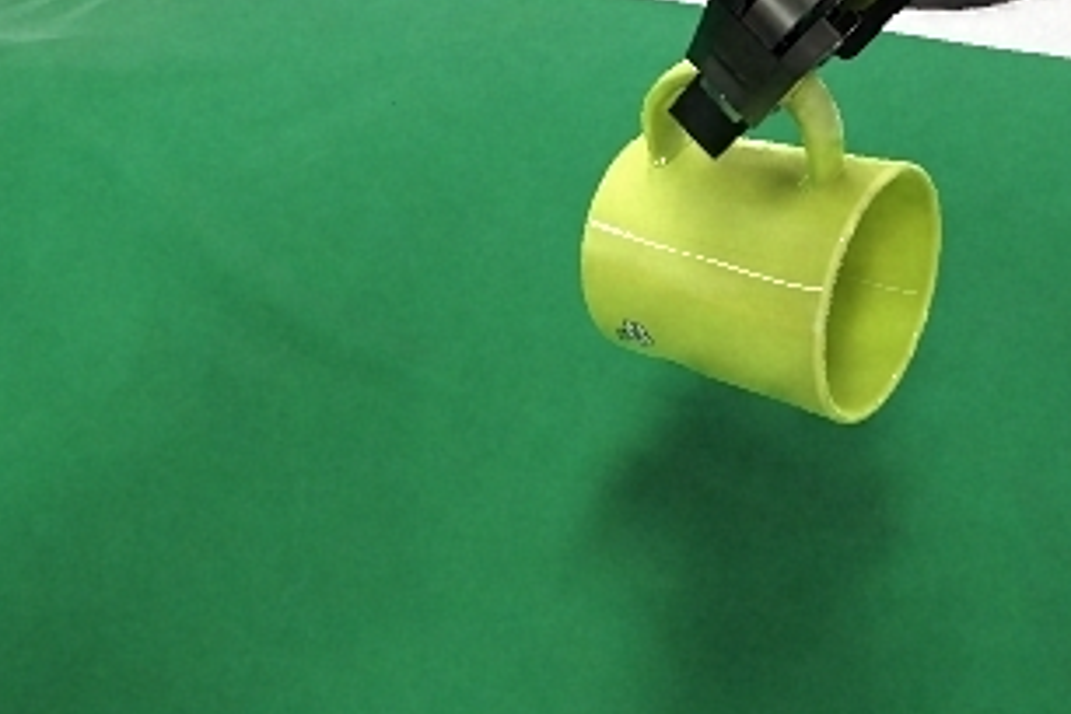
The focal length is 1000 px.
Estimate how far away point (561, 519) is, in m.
0.39
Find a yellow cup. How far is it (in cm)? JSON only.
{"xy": [782, 239], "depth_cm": 29.8}
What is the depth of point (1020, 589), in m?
0.35
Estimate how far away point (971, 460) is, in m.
0.40
